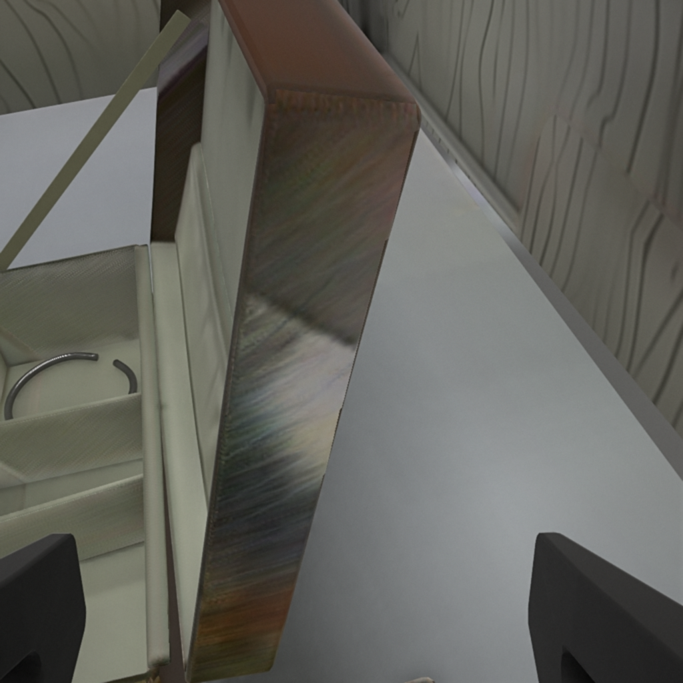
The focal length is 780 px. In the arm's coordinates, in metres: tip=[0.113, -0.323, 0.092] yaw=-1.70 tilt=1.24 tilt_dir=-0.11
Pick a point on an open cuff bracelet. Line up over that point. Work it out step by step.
Open cuff bracelet: at (51, 363)
Where the gripper would land: below the picture
Offset right in the picture ≈ -0.160 m
Offset up in the picture ≈ 0.246 m
Picture right, in the arm's axes = (cos(yaw), sin(yaw)) = (cos(-1.70), sin(-1.70)) = (-0.129, -0.992)
Picture up, in the arm's axes = (-sin(yaw), cos(yaw)) = (0.992, -0.129)
Move = offset right × picture right + offset up × picture up = -0.160 × (-0.129, -0.992) + 0.246 × (0.992, -0.129) = (0.265, 0.127) m
Target = tip + move = (0.113, -0.323) + (0.265, 0.127) = (0.378, -0.196) m
Length of the move = √(0.265² + 0.127²) = 0.294 m
Lined up to begin with (within 0.02 m)? 0.294 ≥ 0.02, so no
